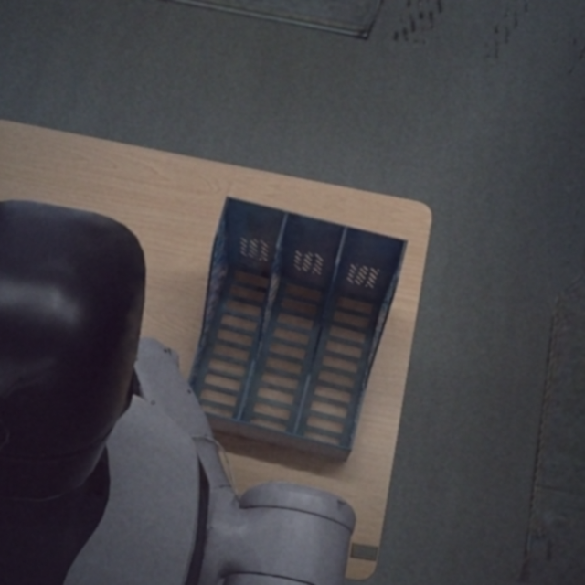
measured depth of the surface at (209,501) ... 46 inches
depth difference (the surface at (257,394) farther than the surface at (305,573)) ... 29 inches
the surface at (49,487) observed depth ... 37 inches
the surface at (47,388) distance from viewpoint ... 33 inches
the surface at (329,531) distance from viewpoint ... 46 inches
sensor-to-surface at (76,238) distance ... 35 inches
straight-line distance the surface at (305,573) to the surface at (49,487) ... 12 inches
